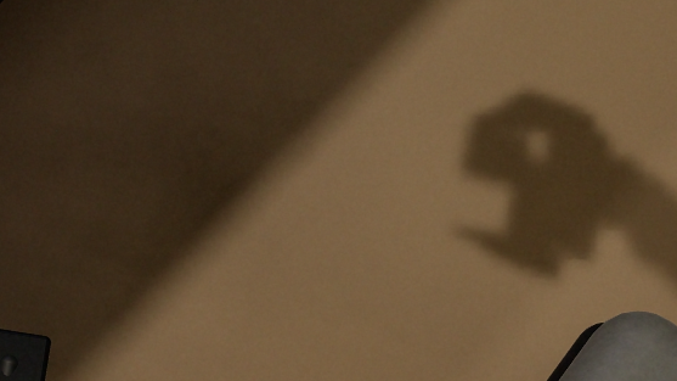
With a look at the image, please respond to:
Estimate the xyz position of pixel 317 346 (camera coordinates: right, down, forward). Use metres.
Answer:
(-0.016, 0.124, 1.537)

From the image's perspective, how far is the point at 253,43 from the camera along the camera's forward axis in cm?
163.4

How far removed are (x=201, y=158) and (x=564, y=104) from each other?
0.315 metres

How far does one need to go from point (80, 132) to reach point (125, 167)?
0.158 feet

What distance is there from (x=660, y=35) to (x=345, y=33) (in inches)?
10.88

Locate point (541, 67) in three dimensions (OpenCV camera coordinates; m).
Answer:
(0.174, -0.105, 1.657)

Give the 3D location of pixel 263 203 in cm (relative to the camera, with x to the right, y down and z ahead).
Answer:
(-6.2, 1.1, 157.9)

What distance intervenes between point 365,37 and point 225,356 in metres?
0.310

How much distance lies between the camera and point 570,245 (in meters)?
1.596

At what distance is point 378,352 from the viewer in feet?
5.056

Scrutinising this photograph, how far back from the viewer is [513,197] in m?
1.607

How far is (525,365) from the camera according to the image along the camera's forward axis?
155.1 centimetres

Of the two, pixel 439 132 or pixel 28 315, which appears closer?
pixel 28 315

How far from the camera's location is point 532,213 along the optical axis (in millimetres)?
1603

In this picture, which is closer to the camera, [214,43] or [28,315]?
[28,315]

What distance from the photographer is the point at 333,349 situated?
153.7cm

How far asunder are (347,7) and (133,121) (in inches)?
8.36

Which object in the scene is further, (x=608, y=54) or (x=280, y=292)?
(x=608, y=54)

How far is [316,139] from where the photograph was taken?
160.6 cm

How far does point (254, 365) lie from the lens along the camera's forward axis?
152.5 cm

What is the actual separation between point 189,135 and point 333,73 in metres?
0.136
